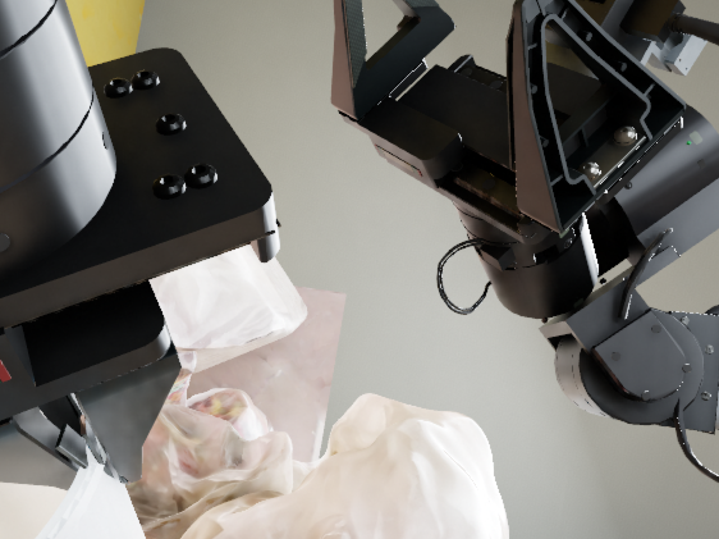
depth reading for the point at (x=188, y=329) (inches) = 32.8
the point at (x=563, y=168) observed depth (inches) = 10.3
the point at (x=81, y=109) z distance from camera (inches) = 4.6
range to the point at (x=598, y=255) (inches) = 16.3
deeper object, the point at (x=696, y=138) vs the point at (x=393, y=529) = point at (x=393, y=529)
